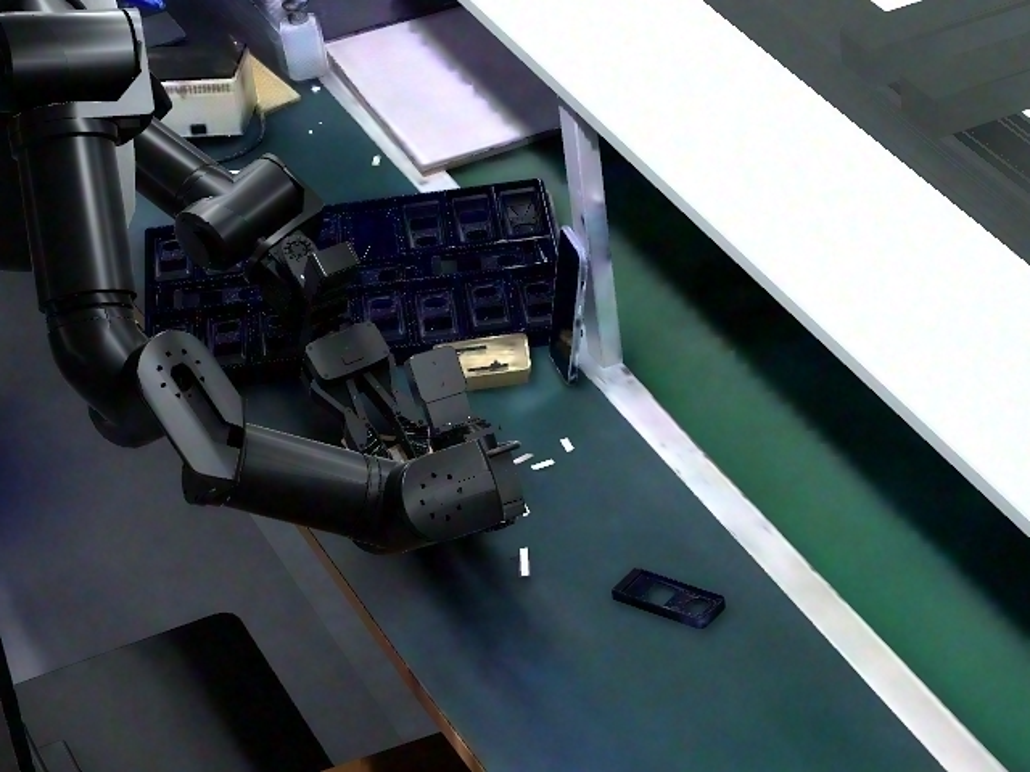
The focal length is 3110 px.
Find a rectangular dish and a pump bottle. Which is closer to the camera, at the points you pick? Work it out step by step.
Rectangular dish: pixel (515, 357), depth ≈ 325.2 cm
Pump bottle: pixel (300, 42), depth ≈ 383.9 cm
Depths: 325.2 < 383.9
Closer to the camera: rectangular dish
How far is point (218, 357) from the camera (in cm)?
331.5
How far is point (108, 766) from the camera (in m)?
3.47
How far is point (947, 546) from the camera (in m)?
2.92
